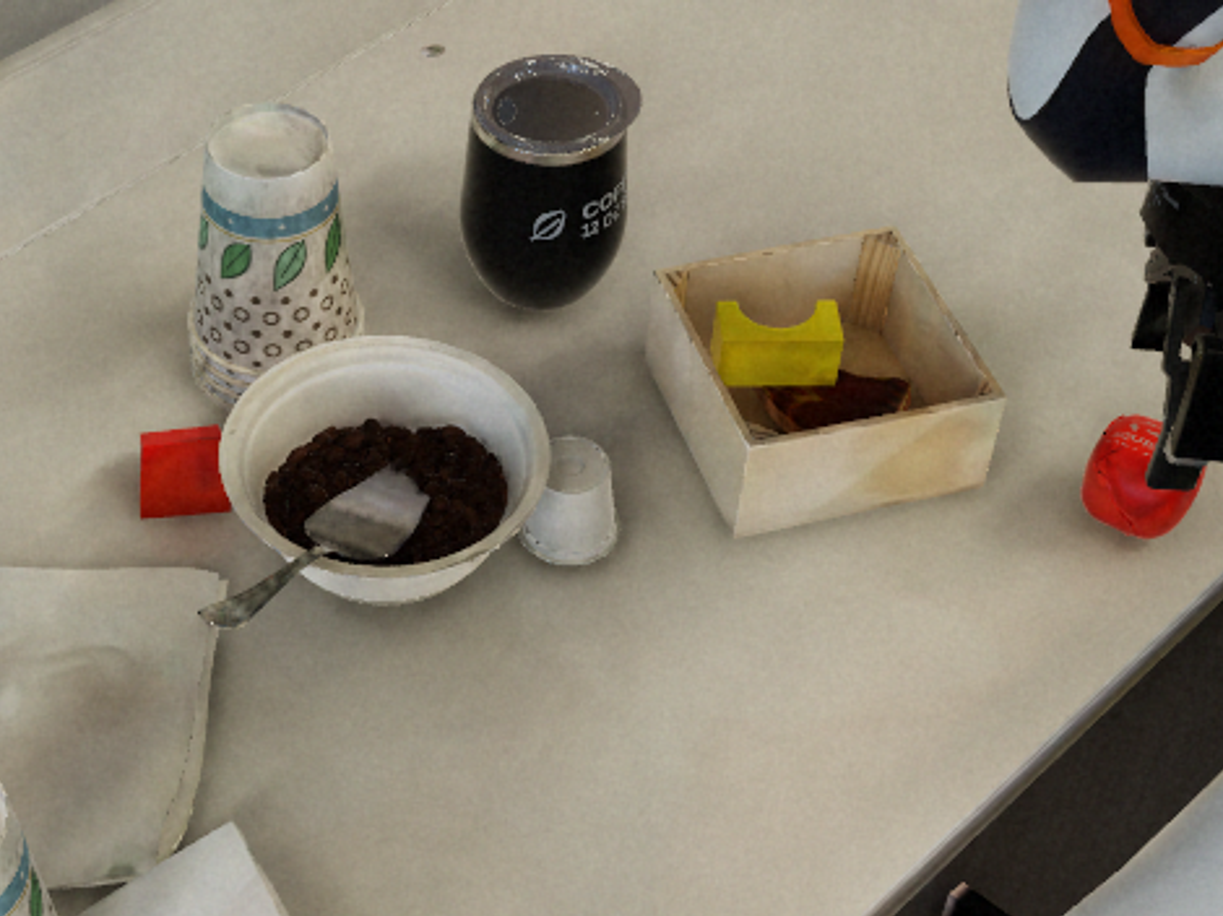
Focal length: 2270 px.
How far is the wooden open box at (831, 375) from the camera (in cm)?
111.7
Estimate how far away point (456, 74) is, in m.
1.356
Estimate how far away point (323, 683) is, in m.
1.048
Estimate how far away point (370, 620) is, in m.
1.073
